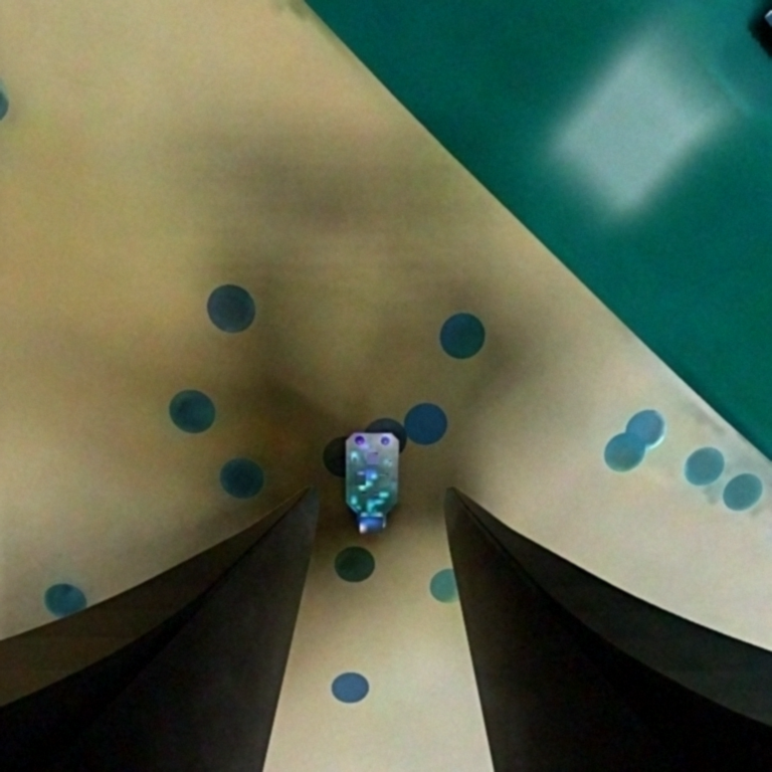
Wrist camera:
Q: lateral offset of the spot at x=149, y=231 from the end effector's fingertips. In cm, please. Leave out the unit. Use signs: + is right. Answer: -8.0
quick check: the spot at x=466, y=382 left or right of the tool tip Answer: right
Relative to my gripper, is the spot at x=275, y=452 on the left or the right? Answer: left
How far in front of the tool tip does the circuit board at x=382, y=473 sit along the gripper's axis, ignoring sideways offset, in cm? Leave out the unit. Answer: 1.8
In gripper-forward terms, how far away is the spot at x=466, y=382 from the tips, in cm? Leave out the unit. Answer: 3.8
How far must I push the gripper forward so the fingertips line up with the spot at x=275, y=452, in cm? Leave out the unit. Answer: 2.2
